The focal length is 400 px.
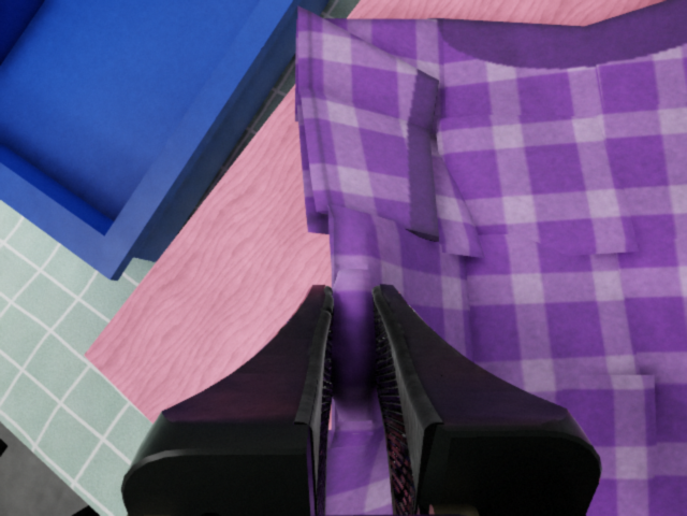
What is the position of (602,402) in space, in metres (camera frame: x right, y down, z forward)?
(0.118, 0.065, 0.183)

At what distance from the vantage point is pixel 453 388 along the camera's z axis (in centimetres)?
6.6

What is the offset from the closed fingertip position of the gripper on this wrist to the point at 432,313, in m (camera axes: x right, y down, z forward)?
(0.034, 0.007, 0.045)

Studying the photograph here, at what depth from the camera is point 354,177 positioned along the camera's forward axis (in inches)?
6.79

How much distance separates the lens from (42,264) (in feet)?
1.15

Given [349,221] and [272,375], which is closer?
[272,375]

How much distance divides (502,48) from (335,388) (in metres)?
0.21

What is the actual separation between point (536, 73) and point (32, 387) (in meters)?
0.43

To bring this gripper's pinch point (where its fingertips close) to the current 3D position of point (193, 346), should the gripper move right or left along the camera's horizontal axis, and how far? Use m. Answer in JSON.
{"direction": "left", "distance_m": 0.088}

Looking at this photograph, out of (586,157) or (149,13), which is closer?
(586,157)

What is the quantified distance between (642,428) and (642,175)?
0.393 ft

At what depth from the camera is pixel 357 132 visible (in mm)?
188

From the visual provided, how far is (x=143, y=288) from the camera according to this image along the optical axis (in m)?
0.24

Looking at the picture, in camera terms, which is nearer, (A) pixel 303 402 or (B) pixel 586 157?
(A) pixel 303 402

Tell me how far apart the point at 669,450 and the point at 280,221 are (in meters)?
0.22

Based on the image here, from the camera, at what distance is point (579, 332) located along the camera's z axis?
0.19 meters

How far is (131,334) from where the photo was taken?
0.23 meters

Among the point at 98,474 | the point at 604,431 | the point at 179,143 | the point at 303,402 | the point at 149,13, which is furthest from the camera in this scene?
the point at 149,13

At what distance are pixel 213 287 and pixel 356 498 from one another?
5.26 inches

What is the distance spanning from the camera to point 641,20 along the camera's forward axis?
212 mm

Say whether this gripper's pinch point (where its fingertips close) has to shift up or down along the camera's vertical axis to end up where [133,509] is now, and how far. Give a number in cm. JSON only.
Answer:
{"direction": "down", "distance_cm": 1.7}

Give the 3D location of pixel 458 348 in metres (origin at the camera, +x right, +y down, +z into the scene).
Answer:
(0.050, 0.039, 0.176)

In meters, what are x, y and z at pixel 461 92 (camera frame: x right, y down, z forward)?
(0.064, -0.090, 0.221)

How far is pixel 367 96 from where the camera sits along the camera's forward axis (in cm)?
20.3

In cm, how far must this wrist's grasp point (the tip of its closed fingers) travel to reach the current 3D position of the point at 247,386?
6.0

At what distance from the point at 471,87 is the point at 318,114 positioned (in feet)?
0.31

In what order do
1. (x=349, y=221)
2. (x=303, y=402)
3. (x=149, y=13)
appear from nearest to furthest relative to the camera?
(x=303, y=402) → (x=349, y=221) → (x=149, y=13)
